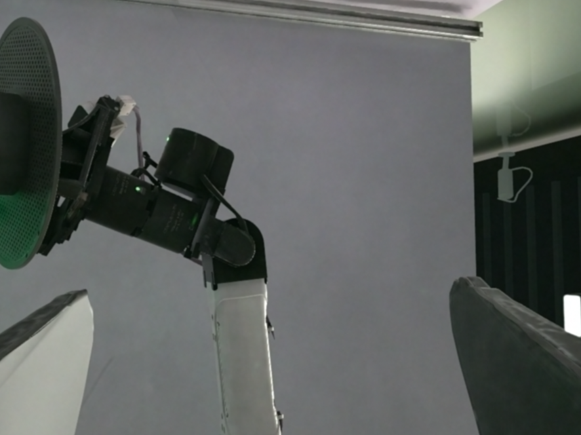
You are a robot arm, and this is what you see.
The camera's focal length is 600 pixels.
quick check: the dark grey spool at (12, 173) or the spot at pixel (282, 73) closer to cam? The dark grey spool at (12, 173) is closer to the camera.
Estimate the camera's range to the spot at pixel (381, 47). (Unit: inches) About 43.3 in.
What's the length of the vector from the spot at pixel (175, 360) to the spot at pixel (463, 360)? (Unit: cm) Straight line: 85.8 cm.
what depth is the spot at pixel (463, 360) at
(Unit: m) Maybe 0.140 m.
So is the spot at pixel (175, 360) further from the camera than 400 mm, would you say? yep
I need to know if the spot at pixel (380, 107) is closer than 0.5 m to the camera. nope
